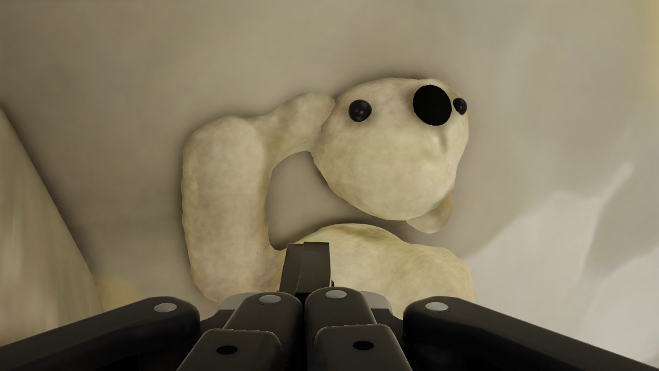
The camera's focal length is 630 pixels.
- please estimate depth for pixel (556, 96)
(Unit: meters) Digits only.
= 0.262
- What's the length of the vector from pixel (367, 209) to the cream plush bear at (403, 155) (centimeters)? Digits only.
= 2.7
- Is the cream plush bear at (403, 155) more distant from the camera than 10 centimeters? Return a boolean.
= true
